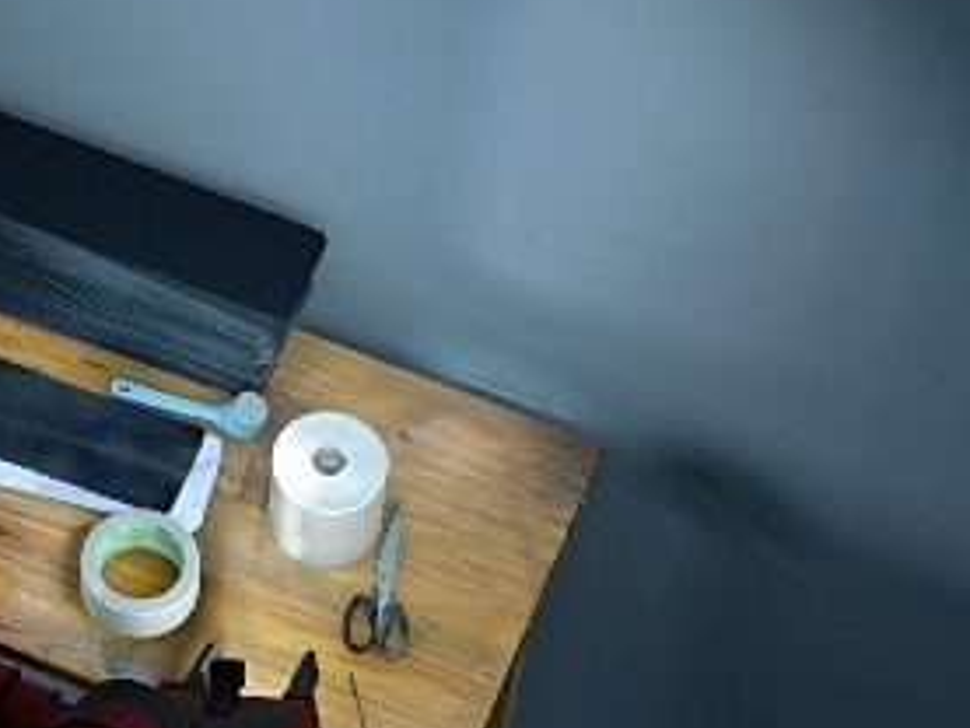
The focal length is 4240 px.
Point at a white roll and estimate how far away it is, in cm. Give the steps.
Pixel: (327, 481)
Edges: (320, 569), (333, 413)
Size in the image = √((333 - 320)² + (569 - 413)²) = 157 px
Physical size ≈ 14.3 cm
Distance = focal length · physical size / size in the image = 4240 · 14.3 / 157 = 386.2 cm
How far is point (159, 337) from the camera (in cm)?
389.2
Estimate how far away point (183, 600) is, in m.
3.742
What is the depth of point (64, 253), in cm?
384.8
